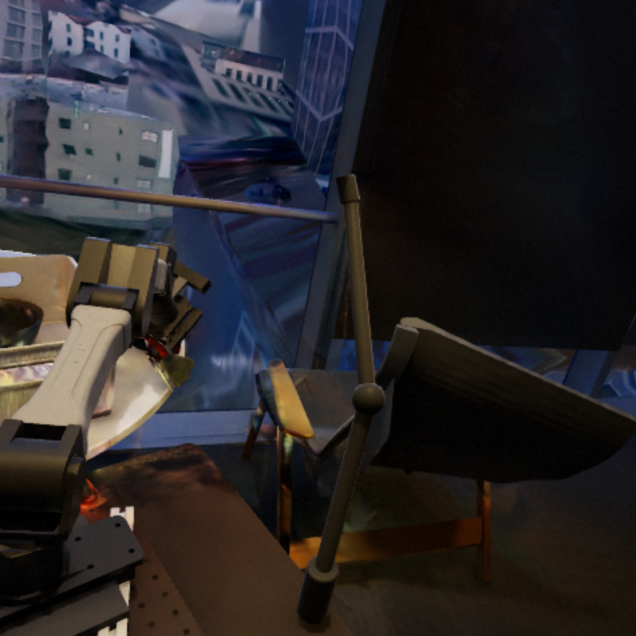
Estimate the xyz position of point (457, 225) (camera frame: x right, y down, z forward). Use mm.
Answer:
(524, -346, 2016)

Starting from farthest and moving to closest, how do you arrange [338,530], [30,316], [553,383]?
[30,316], [553,383], [338,530]

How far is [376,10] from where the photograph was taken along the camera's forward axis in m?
1.656

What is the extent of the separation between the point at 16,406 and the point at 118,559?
437mm

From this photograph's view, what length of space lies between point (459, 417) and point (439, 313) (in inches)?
41.44

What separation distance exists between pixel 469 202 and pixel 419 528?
1150 millimetres

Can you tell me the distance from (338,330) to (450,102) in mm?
891

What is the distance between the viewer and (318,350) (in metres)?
2.090

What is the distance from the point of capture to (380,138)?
1786mm

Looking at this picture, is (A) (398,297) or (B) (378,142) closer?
(B) (378,142)

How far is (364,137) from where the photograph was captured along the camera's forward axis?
1.770 meters

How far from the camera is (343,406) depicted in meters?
1.814

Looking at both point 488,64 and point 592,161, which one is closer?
point 488,64

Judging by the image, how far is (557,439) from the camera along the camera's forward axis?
117.0cm

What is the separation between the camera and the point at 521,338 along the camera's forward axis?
2.367 metres

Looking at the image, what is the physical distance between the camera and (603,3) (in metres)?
1.790

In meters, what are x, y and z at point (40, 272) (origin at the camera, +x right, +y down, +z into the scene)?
(-0.576, -0.095, 1.183)
